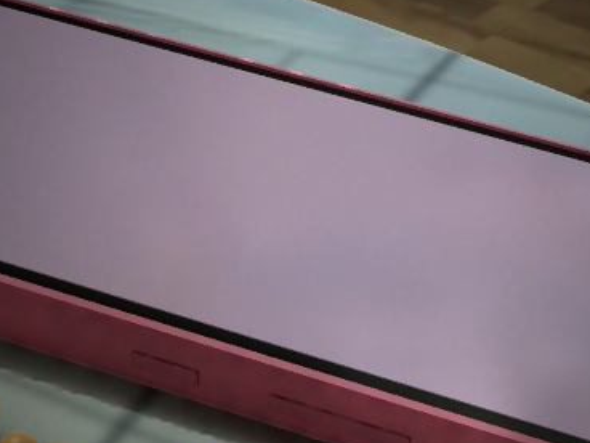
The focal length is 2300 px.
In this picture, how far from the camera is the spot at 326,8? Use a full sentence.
Judging by eye, the spot at 326,8 is 40.7 cm from the camera.
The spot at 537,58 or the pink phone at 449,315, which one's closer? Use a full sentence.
Between the pink phone at 449,315 and the spot at 537,58, the one that comes first in depth is the pink phone at 449,315.
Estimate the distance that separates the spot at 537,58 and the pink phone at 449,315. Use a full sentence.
Going straight from the spot at 537,58 to the pink phone at 449,315 covers 173.8 cm.
